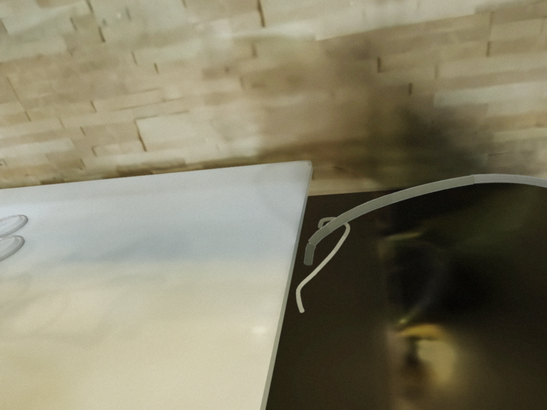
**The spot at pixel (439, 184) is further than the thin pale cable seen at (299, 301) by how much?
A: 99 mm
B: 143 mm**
A

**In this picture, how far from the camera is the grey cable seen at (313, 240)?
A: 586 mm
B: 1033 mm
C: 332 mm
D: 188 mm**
A

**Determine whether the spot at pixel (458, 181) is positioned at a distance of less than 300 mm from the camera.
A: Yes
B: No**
B

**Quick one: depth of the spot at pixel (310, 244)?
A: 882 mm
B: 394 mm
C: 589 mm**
C

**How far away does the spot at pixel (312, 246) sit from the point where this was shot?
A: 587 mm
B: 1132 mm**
A

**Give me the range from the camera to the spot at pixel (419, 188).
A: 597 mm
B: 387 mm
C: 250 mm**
A

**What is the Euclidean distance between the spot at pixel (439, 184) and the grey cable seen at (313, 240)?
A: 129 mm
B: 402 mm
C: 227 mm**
C

